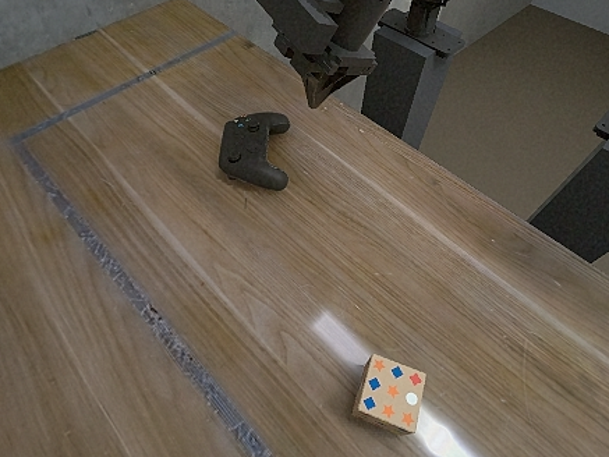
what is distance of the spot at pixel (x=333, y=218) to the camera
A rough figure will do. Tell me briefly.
Maybe 53 centimeters.
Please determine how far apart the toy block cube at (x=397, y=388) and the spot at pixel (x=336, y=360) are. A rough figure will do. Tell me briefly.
It's about 9 centimeters.
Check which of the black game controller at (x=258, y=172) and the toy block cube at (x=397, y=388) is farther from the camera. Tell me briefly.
The black game controller is further away.
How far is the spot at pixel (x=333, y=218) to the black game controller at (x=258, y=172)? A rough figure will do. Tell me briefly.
About 13 centimeters, straight-line.
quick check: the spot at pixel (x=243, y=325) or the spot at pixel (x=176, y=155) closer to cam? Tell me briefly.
The spot at pixel (x=243, y=325), by the look of it.
